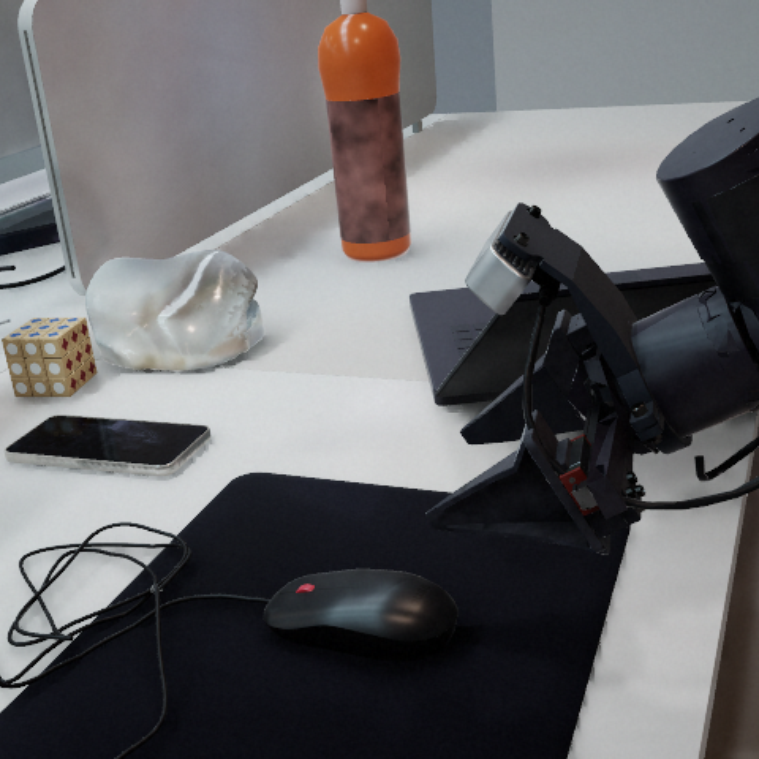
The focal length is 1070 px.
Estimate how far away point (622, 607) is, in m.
0.597
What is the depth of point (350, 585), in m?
0.590
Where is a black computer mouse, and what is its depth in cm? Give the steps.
Pixel: (358, 620)
Opposite edges: (354, 654), (368, 569)
Size in the image = sqrt((368 - 354)^2 + (654 - 569)^2) = 86 px
Actual size: about 4.9 cm
Distance from the camera = focal length * actual size / size in the image = 1070 * 4.9 / 86 = 61.0 cm
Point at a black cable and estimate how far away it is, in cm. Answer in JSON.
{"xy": [59, 639], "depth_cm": 60.3}
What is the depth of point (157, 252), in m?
1.292
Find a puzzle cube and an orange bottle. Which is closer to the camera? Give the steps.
Puzzle cube: pixel (57, 348), depth: about 96.4 cm
Orange bottle: pixel (364, 135), depth: about 122.4 cm
Compare the depths: 96.4 < 122.4
Closer to the camera: puzzle cube
